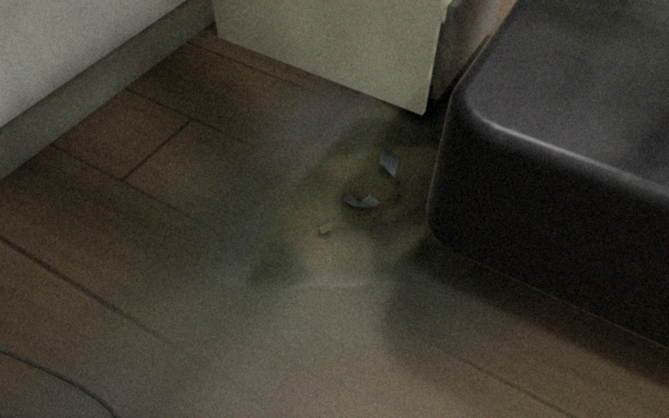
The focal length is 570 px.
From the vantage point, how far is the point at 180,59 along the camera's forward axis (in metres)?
1.206

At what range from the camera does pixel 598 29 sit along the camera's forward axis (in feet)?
2.421

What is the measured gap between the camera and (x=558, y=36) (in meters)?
0.726

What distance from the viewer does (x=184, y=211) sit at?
3.079 ft

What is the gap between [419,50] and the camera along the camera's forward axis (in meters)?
1.001

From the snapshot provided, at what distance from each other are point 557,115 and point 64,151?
83.8cm

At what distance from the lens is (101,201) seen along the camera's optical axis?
0.950 m

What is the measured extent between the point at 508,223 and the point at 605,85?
0.641ft

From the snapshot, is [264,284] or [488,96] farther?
[264,284]

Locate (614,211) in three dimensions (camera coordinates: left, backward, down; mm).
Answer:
(-294, -593, 2)

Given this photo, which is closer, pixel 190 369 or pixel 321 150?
pixel 190 369

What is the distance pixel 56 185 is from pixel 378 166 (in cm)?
56.0

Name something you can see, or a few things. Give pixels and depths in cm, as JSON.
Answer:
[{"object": "paper scrap", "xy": [362, 203], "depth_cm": 94.9}]

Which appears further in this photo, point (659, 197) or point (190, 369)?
point (190, 369)

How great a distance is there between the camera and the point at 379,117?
3.588 feet

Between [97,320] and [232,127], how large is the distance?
17.09 inches

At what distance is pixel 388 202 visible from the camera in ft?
3.136

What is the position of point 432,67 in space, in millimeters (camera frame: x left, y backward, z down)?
(-178, -1025, -257)
